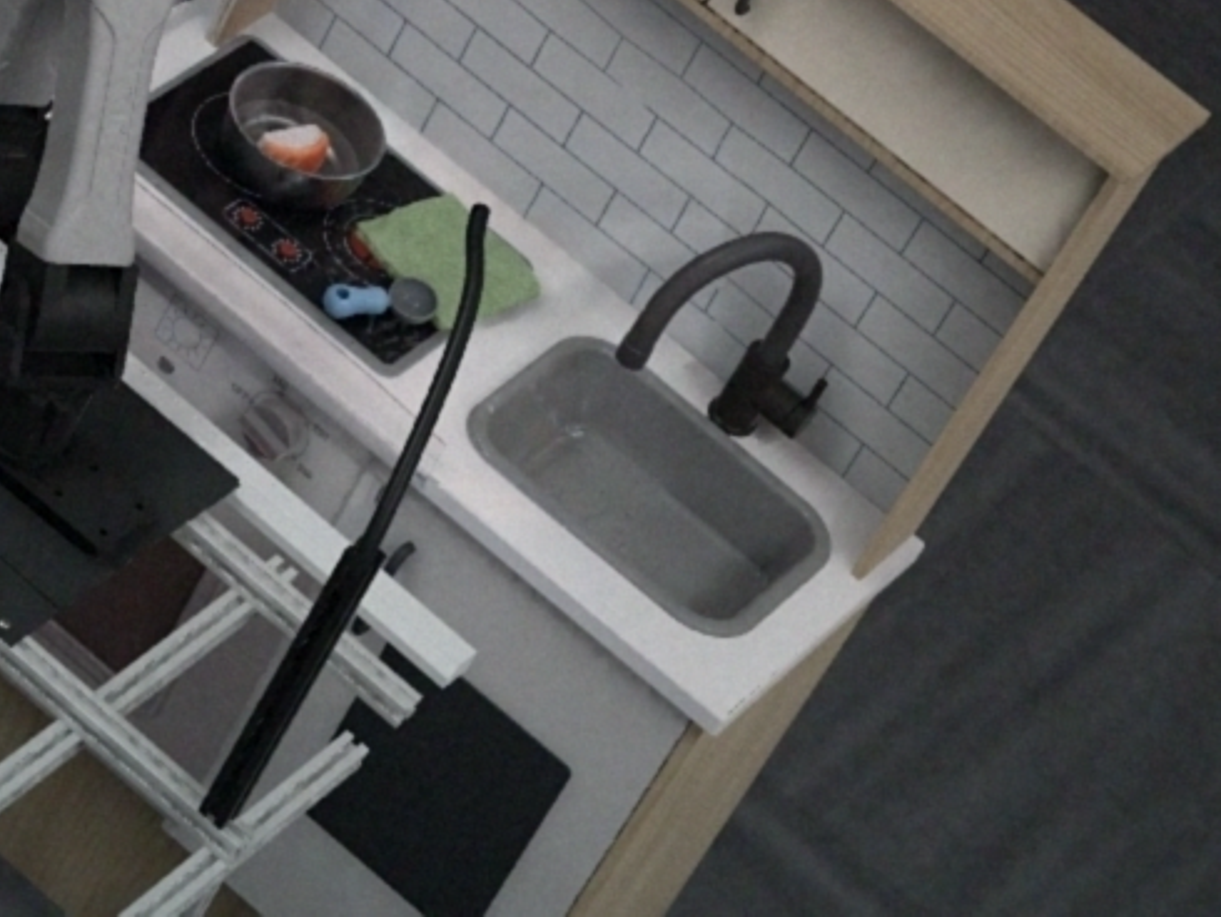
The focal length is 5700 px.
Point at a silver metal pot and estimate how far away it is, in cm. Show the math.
Position in the image: (265, 90)
Endpoints: (239, 76), (353, 190)
Span in pixels = sqrt((353 - 239)**2 + (190 - 76)**2) = 161 px
Real span ~ 11.7 cm
Distance from the camera = focal length * real span / span in pixels = 5700 * 11.7 / 161 = 414.2 cm
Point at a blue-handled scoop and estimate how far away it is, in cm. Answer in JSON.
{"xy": [404, 297], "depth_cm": 400.7}
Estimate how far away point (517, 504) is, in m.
3.915
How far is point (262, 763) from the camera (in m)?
3.559
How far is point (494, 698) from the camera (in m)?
3.961
